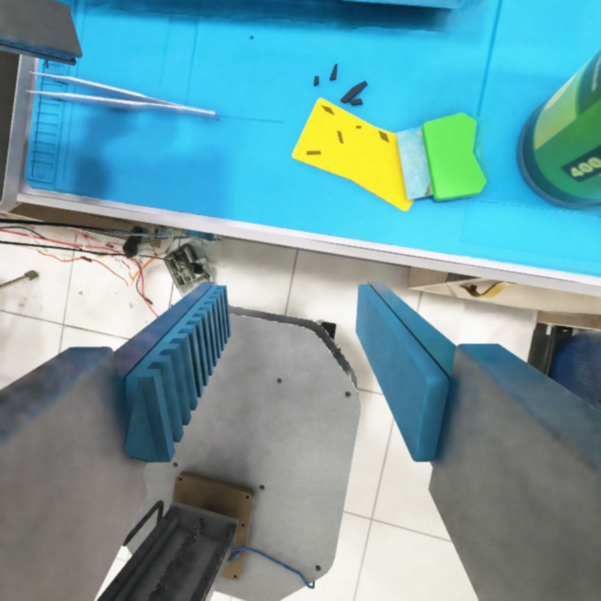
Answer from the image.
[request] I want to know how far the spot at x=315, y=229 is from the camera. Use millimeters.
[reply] ~173 mm
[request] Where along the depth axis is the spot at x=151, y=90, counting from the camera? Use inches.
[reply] ~7.3 in
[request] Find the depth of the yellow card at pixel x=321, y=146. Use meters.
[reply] ~0.169 m
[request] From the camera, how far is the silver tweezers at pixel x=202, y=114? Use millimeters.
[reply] ~174 mm
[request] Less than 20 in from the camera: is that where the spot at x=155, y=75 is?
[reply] yes
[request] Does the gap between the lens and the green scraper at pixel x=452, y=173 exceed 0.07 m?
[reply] yes
